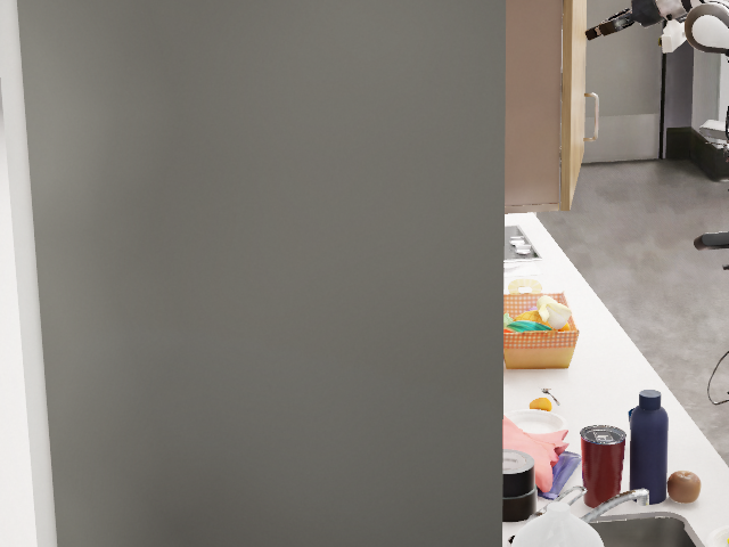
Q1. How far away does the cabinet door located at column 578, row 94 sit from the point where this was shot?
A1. 4.12 meters

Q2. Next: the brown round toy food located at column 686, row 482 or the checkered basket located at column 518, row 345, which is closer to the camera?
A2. the brown round toy food

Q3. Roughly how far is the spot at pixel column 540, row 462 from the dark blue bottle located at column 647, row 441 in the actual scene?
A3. 0.24 meters

